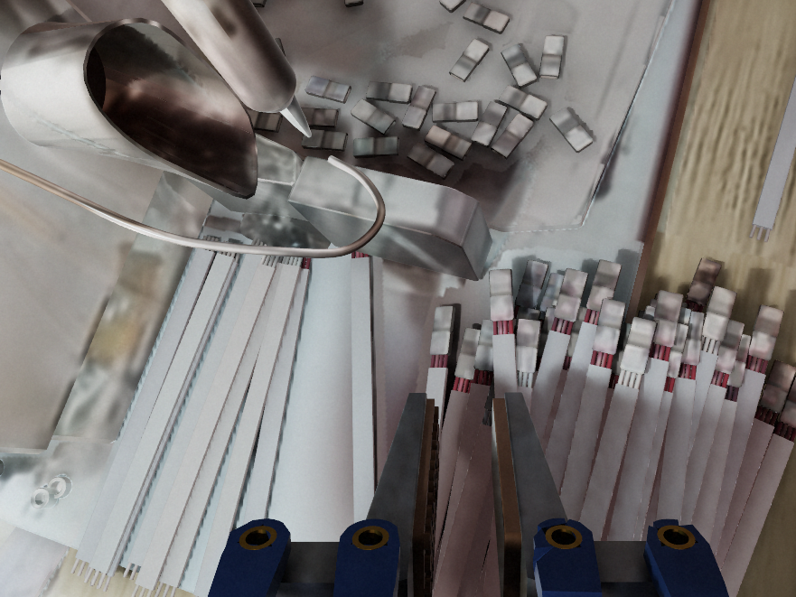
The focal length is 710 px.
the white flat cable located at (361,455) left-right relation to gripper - Left.
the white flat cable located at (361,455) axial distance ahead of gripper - 3 cm.
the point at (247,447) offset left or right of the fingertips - Left 7 cm.
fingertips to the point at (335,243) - 8 cm.
